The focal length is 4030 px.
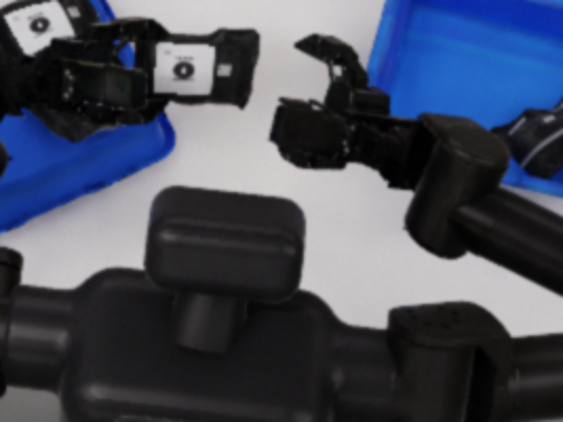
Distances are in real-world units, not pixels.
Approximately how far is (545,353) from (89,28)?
2.254ft

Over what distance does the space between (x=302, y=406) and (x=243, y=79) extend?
0.684m

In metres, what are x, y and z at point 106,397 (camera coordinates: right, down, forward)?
(-0.165, 0.176, 3.798)

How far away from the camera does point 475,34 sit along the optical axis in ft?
15.278

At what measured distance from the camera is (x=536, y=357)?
3.914 m

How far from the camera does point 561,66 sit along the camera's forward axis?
4.650 meters

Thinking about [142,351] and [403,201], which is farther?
[403,201]

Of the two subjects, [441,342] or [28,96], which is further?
[28,96]

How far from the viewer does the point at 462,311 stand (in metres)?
3.885

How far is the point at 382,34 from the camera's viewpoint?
4.575 m

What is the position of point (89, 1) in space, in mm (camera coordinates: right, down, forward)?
(-216, -237, 4540)

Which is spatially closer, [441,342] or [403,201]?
[441,342]

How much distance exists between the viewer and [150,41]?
14.321 feet

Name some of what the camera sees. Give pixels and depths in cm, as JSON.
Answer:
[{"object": "black packet", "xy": [207, 55], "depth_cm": 438.7}]

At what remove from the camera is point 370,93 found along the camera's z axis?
423.8 centimetres

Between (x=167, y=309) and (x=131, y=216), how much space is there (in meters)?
0.720

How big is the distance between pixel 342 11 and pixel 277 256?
3.063 ft

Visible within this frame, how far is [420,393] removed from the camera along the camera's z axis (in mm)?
3850
